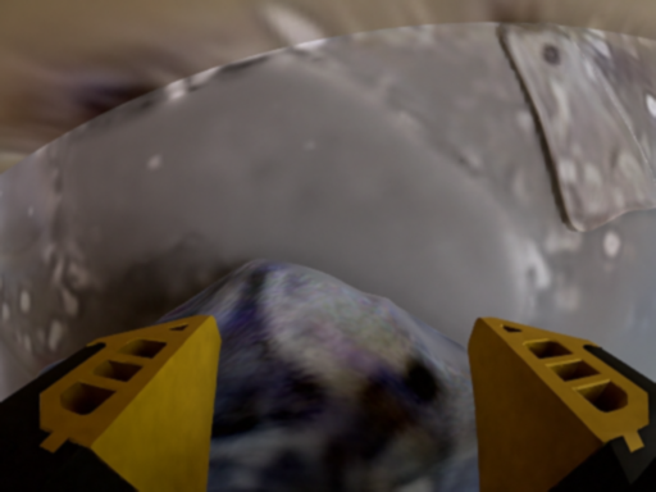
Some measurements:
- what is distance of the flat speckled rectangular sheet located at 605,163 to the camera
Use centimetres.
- Approximately 15.5 cm
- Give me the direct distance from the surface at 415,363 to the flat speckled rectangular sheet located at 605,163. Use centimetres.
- Approximately 17.7 cm
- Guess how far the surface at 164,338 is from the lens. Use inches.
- Approximately 2.9 in
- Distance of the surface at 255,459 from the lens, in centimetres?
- Approximately 8.7 cm
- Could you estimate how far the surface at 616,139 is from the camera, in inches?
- Approximately 6.1 in
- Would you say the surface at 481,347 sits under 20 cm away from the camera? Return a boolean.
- True
